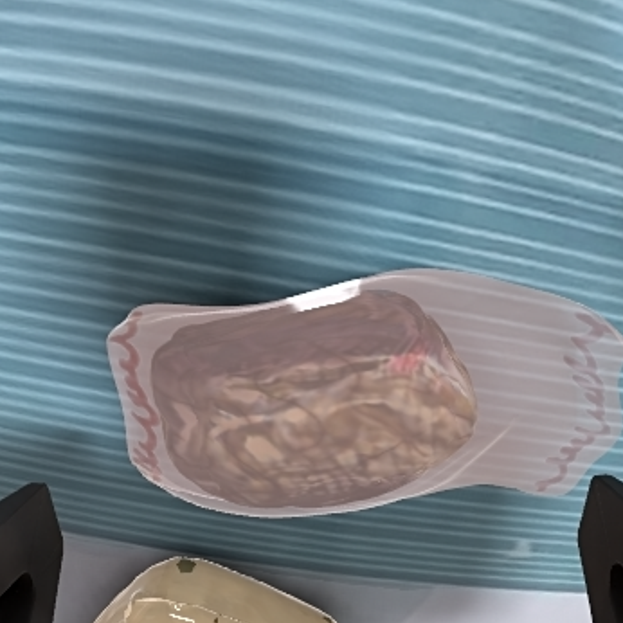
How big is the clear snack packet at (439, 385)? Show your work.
Real size ≈ 8.9 cm
Opposite edges: (122, 410), (619, 371)
Size in pixels = sqrt((619 - 122)^2 + (410 - 371)^2) = 499 px
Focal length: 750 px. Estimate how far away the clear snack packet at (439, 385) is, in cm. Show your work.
Distance from the camera = focal length * real size / size in pixels = 750 * 8.9 / 499 = 13.4 cm
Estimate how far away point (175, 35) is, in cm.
10.5
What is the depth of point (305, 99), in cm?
11.2
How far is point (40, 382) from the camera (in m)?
0.146
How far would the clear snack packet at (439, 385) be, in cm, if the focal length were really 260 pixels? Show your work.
Distance from the camera = focal length * real size / size in pixels = 260 * 8.9 / 499 = 4.6 cm
